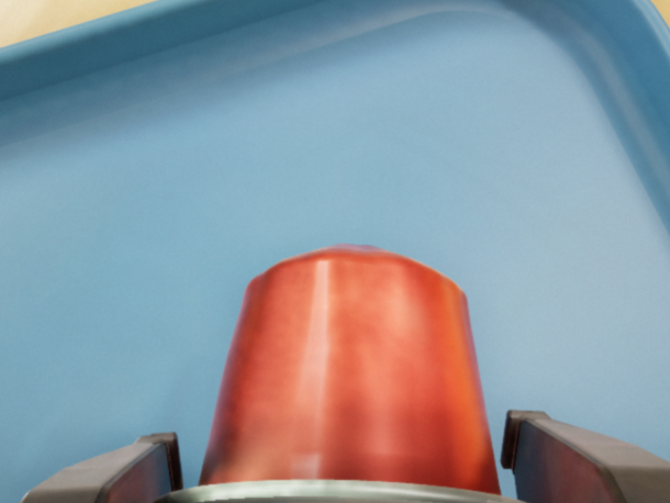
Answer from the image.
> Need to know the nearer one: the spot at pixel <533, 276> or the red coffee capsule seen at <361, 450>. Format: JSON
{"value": "red coffee capsule seen at <361, 450>"}
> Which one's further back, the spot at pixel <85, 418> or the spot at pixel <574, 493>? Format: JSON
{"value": "spot at pixel <85, 418>"}
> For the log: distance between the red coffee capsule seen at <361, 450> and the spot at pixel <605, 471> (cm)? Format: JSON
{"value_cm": 1.9}
